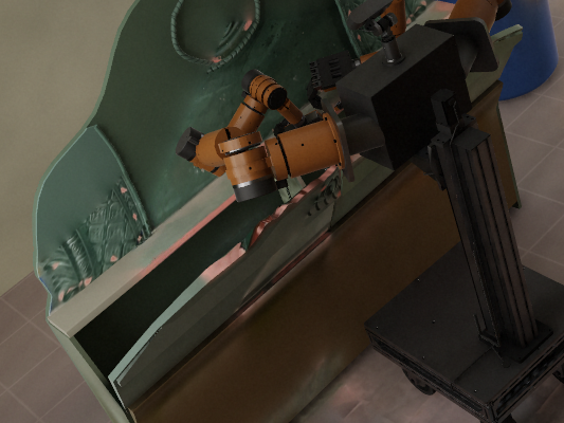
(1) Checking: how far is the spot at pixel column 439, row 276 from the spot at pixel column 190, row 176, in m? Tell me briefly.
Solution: Straight line: 0.98 metres.
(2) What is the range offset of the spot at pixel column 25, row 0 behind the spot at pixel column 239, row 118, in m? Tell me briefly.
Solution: The spot at pixel column 25, row 0 sits 1.66 metres further back.
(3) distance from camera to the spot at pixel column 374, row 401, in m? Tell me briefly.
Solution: Estimated at 3.97 metres.
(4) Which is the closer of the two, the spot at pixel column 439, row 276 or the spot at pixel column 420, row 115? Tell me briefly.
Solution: Closer: the spot at pixel column 420, row 115
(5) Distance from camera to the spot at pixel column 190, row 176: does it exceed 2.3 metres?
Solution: Yes
